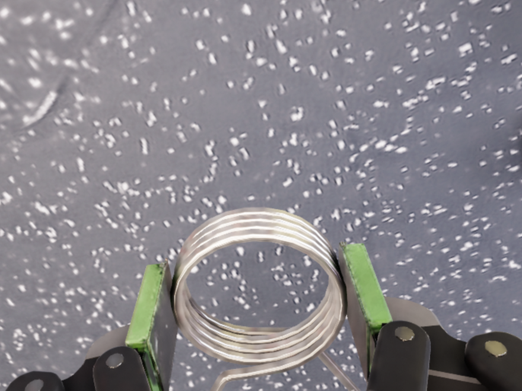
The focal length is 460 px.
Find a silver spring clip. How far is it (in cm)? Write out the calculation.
Pixel: (193, 320)
Endpoints: (174, 316), (346, 293)
Size in the image = √((346 − 174)² + (316 − 293)²) = 174 px
True size ≈ 5.7 cm
Depth = focal length × true size ÷ size in the image = 460 × 5.7 ÷ 174 = 15.1 cm
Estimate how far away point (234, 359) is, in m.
0.164
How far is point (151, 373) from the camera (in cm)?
12.6
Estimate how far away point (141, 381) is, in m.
0.109
